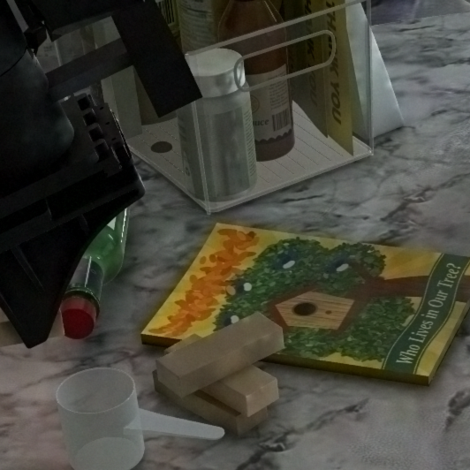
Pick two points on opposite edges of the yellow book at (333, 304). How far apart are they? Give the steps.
True size ≈ 19.3 cm
Edge pixels: (180, 281), (461, 323)
Size in the image = sqrt((461 - 180)^2 + (323 - 281)^2) = 284 px
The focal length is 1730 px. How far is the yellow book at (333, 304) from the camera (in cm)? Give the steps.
Depth = focal length * true size / size in the image = 1730 * 19.3 / 284 = 117.6 cm
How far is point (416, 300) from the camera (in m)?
1.105
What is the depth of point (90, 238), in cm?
92.5
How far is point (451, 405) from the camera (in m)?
1.027
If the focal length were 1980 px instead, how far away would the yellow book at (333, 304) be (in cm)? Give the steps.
Depth = focal length * true size / size in the image = 1980 * 19.3 / 284 = 134.6 cm
